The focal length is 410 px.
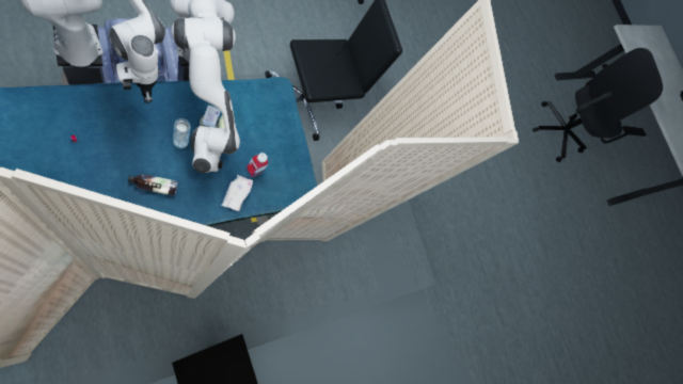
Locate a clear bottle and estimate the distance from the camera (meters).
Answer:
(179, 140), 1.790 meters

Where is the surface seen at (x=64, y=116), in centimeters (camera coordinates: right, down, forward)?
(-116.7, -31.7, 173.1)

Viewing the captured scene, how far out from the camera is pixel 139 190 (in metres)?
1.761

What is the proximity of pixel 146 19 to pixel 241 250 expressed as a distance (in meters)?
0.971

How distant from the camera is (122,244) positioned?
4.136ft

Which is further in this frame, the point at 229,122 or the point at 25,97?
the point at 25,97

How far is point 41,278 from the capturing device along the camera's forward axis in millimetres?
1416

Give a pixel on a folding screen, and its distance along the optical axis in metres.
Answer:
(45, 278), 1.462 metres

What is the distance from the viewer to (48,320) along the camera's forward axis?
1.932m

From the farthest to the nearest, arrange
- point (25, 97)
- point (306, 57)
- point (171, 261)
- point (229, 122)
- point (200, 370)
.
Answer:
point (306, 57) → point (200, 370) → point (25, 97) → point (229, 122) → point (171, 261)

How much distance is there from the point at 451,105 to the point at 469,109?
0.356ft

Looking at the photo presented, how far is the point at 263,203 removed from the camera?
6.421 ft

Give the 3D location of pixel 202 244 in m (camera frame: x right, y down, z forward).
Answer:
(-0.353, 0.134, 1.042)

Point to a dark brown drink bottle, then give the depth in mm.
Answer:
[141,184], 1718 mm

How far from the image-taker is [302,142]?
2.134 meters

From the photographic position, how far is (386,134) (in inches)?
82.14

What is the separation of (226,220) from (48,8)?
1.029 m

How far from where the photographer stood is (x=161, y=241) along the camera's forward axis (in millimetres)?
1101

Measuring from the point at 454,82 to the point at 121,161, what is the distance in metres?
1.428

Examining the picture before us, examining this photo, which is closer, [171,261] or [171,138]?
[171,261]
